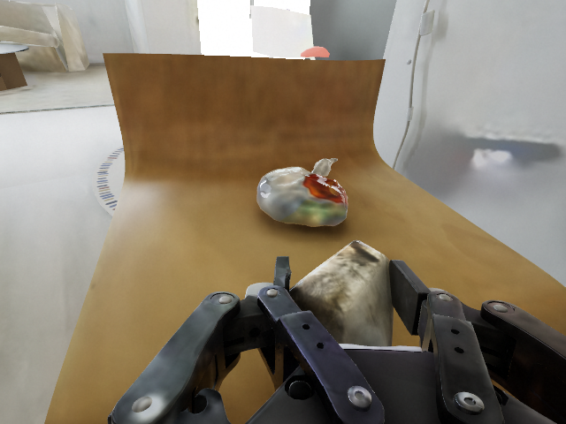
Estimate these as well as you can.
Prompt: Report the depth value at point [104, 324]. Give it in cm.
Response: About 17.9 centimeters

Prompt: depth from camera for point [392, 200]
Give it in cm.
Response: About 33.8 centimeters

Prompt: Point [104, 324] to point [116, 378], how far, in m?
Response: About 0.038 meters

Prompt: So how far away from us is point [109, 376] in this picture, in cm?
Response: About 15.4 centimeters

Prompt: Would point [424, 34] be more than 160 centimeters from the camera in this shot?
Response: No

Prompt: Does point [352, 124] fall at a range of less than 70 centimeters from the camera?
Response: Yes

